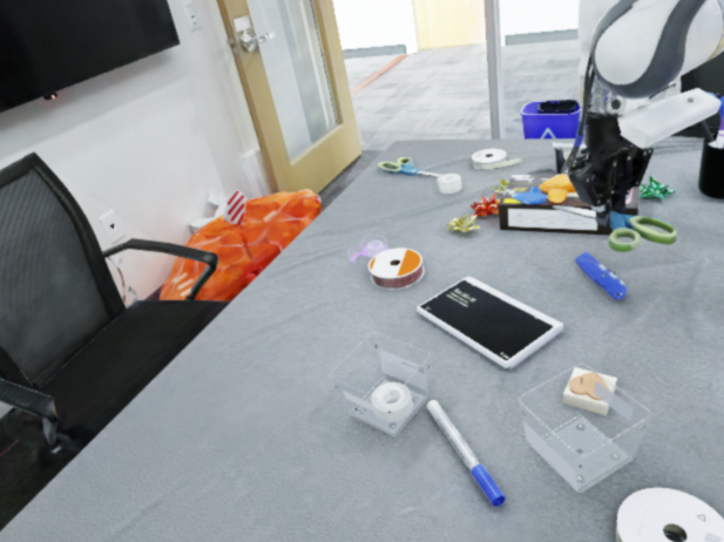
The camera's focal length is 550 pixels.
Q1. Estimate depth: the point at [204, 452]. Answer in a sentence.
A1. The distance from the camera to the point at [204, 452] is 737 millimetres.

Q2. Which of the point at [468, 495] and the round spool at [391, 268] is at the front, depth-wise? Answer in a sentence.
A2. Comparing the point at [468, 495] with the round spool at [391, 268], the nearer to the camera is the point at [468, 495].

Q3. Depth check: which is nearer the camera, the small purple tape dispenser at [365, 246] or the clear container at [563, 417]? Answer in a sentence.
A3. Weighing the small purple tape dispenser at [365, 246] against the clear container at [563, 417] for camera distance, the nearer is the clear container.

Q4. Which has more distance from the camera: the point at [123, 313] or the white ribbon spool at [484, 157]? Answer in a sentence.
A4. Between the white ribbon spool at [484, 157] and the point at [123, 313], the greater distance from the camera belongs to the point at [123, 313].

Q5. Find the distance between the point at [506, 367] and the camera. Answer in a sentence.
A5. The point at [506, 367] appears at a camera distance of 753 millimetres.

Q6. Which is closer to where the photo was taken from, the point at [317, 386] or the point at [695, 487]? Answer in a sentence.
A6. Comparing the point at [317, 386] and the point at [695, 487], the smaller distance from the camera belongs to the point at [695, 487].

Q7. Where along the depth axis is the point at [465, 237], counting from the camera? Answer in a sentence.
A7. The z-distance from the camera to the point at [465, 237] is 1075 millimetres.

